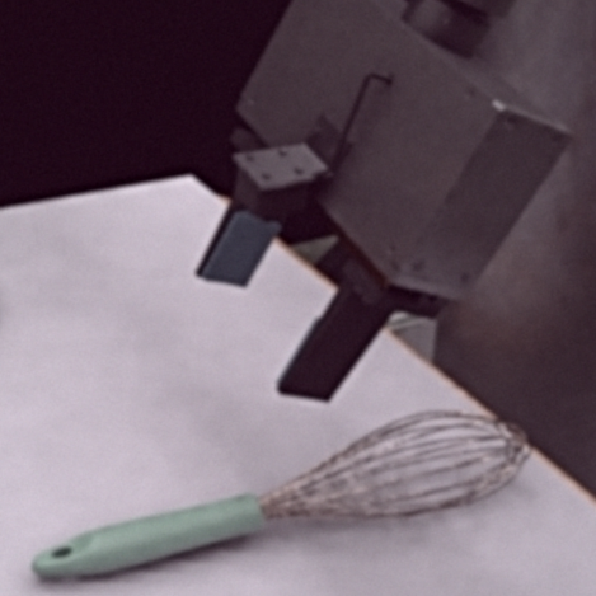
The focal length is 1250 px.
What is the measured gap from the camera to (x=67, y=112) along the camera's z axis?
6.711 ft

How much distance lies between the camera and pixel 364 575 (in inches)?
26.80

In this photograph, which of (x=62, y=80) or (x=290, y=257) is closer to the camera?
(x=290, y=257)

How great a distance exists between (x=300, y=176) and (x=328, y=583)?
0.801 ft

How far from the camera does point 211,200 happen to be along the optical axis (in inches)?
43.09

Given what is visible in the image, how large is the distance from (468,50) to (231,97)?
1.686m

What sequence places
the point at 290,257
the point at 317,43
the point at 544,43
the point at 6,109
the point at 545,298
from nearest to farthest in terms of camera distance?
1. the point at 317,43
2. the point at 544,43
3. the point at 545,298
4. the point at 290,257
5. the point at 6,109

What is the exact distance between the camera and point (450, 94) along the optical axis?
502 mm

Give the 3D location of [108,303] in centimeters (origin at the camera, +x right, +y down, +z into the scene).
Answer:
(-14.1, 0.4, 92.6)

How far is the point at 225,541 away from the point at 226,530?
0.81 inches

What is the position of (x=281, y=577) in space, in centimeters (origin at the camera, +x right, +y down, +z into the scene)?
(-0.9, 15.0, 67.4)

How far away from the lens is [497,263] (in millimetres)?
905

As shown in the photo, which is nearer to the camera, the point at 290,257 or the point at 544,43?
the point at 544,43

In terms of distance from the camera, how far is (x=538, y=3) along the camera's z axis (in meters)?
0.813

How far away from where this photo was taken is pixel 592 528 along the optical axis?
728 mm

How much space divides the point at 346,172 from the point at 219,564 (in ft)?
0.823

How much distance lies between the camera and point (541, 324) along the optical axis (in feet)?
2.984
